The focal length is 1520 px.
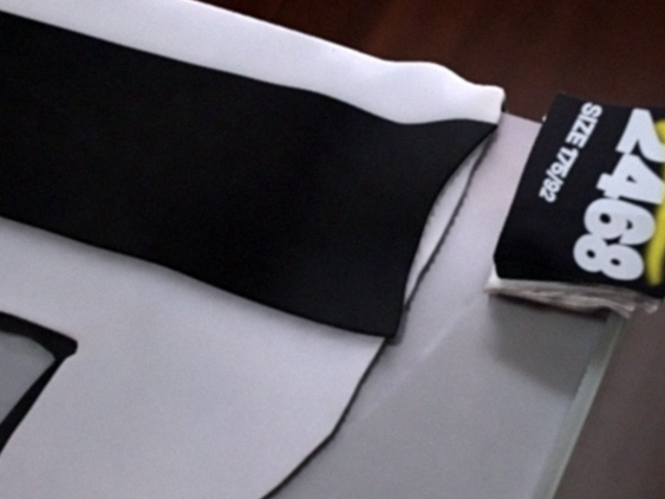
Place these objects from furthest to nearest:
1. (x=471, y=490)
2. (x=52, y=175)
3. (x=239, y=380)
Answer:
1. (x=52, y=175)
2. (x=239, y=380)
3. (x=471, y=490)

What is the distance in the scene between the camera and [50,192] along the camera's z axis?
4.365 feet

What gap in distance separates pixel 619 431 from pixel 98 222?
48.4cm

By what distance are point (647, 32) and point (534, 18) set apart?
0.558ft

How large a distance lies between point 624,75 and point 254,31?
3.088 ft

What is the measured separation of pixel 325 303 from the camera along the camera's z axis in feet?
4.021

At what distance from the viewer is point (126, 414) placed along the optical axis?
121.6 centimetres

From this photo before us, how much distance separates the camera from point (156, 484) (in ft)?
3.874

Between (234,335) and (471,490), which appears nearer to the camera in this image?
(471,490)

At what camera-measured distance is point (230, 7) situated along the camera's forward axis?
2236mm

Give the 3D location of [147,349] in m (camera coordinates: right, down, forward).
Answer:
(-0.150, 0.081, 1.243)

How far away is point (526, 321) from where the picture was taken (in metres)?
1.202

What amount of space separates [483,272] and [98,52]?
0.418 metres

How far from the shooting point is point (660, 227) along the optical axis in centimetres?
114.4

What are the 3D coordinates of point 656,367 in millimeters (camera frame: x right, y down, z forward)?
(303, 110, 1404)

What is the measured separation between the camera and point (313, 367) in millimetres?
1207

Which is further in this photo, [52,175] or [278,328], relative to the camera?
[52,175]
